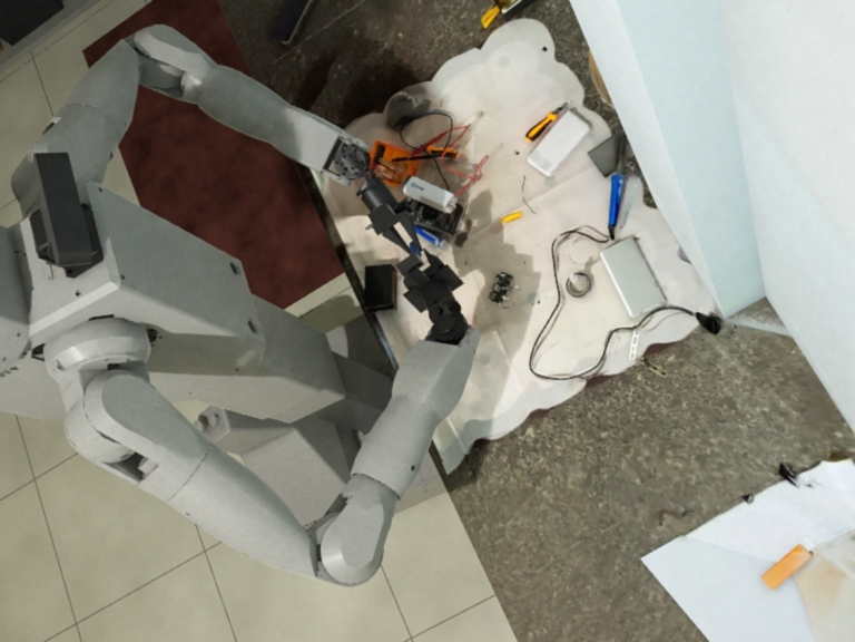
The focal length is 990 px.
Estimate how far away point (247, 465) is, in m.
2.466
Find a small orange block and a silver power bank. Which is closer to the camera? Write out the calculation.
Small orange block: pixel (799, 554), depth ≈ 169.4 cm
Silver power bank: pixel (623, 275), depth ≈ 192.6 cm
Comparison: 169.4 < 192.6
Closer: small orange block
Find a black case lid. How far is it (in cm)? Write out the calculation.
Position in the image: (383, 288)
Opposite edges: (378, 265), (378, 306)
Size in pixels = 306 − 265 = 41 px
Real size ≈ 9.0 cm
Depth = focal length × real size / size in pixels = 990 × 9.0 / 41 = 217.3 cm
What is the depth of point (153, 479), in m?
1.464
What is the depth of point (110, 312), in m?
1.455
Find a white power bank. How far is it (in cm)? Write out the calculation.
Position in the image: (547, 158)
Opposite edges: (538, 169), (581, 119)
Size in pixels = √((581 − 538)² + (169 − 119)²) = 66 px
Real size ≈ 13.4 cm
Depth = focal length × real size / size in pixels = 990 × 13.4 / 66 = 201.0 cm
